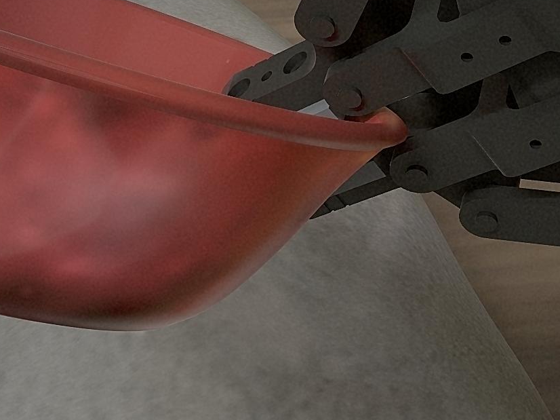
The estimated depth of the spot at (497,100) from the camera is 38.6 centimeters.
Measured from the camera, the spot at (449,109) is 40.6 centimeters away.
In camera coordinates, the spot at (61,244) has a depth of 32.7 centimeters.
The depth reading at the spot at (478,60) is 36.6 centimeters.
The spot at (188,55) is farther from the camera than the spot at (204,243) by 10.4 centimeters.
